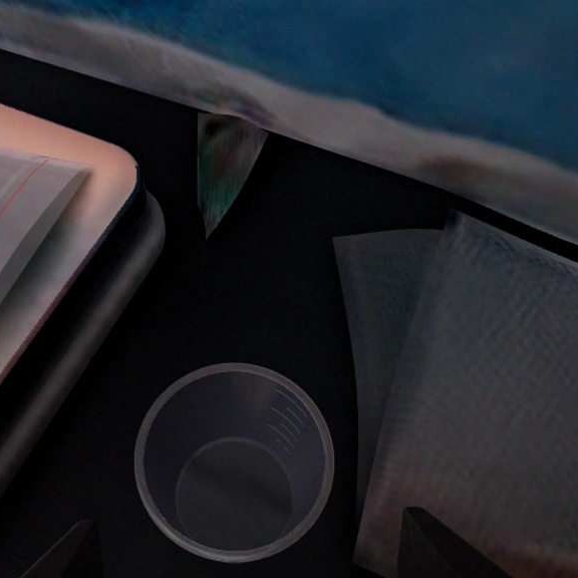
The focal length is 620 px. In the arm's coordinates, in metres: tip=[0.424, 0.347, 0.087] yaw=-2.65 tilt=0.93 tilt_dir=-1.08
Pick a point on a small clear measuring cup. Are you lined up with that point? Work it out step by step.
Small clear measuring cup: pixel (200, 453)
Spot straight below the gripper: (247, 550)
Offset right in the picture: about -0.011 m
Offset up in the picture: about 0.028 m
Picture right, in the arm's axes = (cos(yaw), sin(yaw)) = (cos(-2.65), sin(-2.65)) = (-0.882, -0.472)
Picture up, in the arm's axes = (-sin(yaw), cos(yaw)) = (0.472, -0.882)
Move = offset right * picture right + offset up * picture up = -0.011 * (-0.882, -0.472) + 0.028 * (0.472, -0.882) = (0.023, -0.020) m
New position = tip + move = (0.424, 0.347) + (0.023, -0.020) = (0.447, 0.327) m
Distance to move = sqrt(0.023^2 + (-0.020)^2) = 0.030 m
Lined up (within 0.02 m)? 0.030 >= 0.02, so no
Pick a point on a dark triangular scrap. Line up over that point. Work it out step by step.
Dark triangular scrap: pixel (229, 156)
Spot straight below the gripper: (247, 550)
Offset right in the picture: about -0.003 m
Offset up in the picture: about 0.124 m
Picture right, in the arm's axes = (cos(yaw), sin(yaw)) = (cos(-2.65), sin(-2.65)) = (-0.882, -0.472)
Picture up, in the arm's axes = (-sin(yaw), cos(yaw)) = (0.472, -0.882)
Move = offset right * picture right + offset up * picture up = -0.003 * (-0.882, -0.472) + 0.124 * (0.472, -0.882) = (0.061, -0.108) m
New position = tip + move = (0.424, 0.347) + (0.061, -0.108) = (0.485, 0.239) m
Distance to move = sqrt(0.061^2 + (-0.108)^2) = 0.124 m
Already lined up (within 0.02 m)? 0.124 >= 0.02, so no
